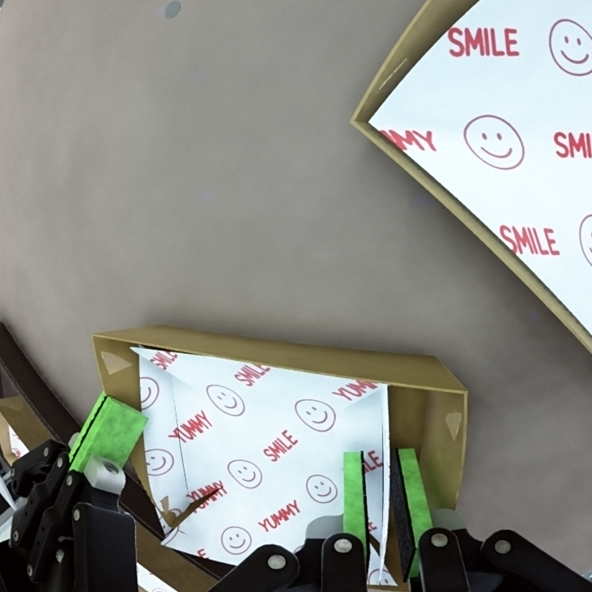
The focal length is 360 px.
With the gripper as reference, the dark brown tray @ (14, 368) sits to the left.
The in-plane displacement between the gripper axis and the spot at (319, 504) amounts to 2.5 centimeters left and 4.0 centimeters down.
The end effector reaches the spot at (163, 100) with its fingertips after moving 8.8 centimeters left, 14.5 centimeters up and 3.7 centimeters forward.
